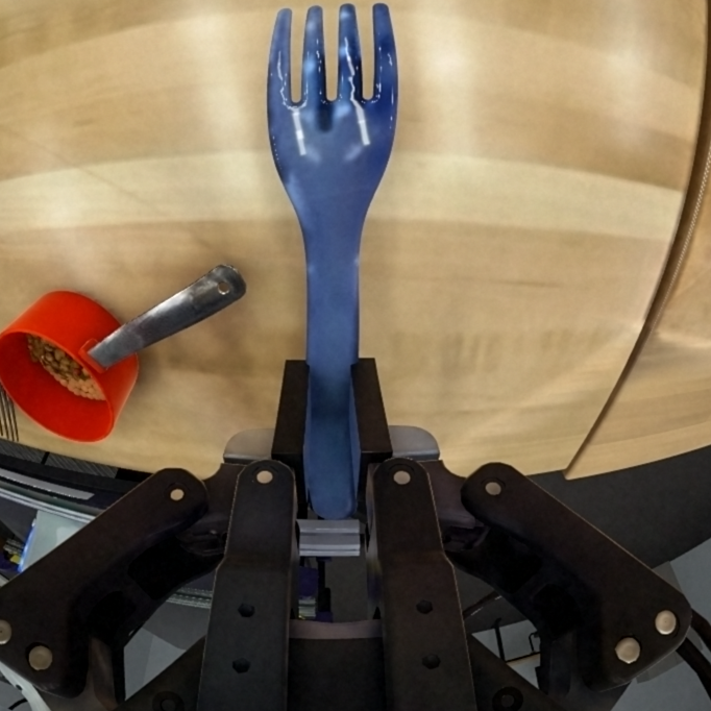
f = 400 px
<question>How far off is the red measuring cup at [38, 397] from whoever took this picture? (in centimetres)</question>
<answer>Approximately 16.8 centimetres.</answer>
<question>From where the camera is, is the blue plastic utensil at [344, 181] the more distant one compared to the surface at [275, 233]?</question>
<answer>no</answer>
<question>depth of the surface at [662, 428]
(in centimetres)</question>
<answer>Roughly 25.1 centimetres from the viewpoint.</answer>
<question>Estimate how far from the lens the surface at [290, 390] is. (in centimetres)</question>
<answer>10.3 centimetres.</answer>
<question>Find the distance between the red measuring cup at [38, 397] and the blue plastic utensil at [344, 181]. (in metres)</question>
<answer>Straight line: 0.205 metres.</answer>
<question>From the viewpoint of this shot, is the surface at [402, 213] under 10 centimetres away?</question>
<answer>no</answer>
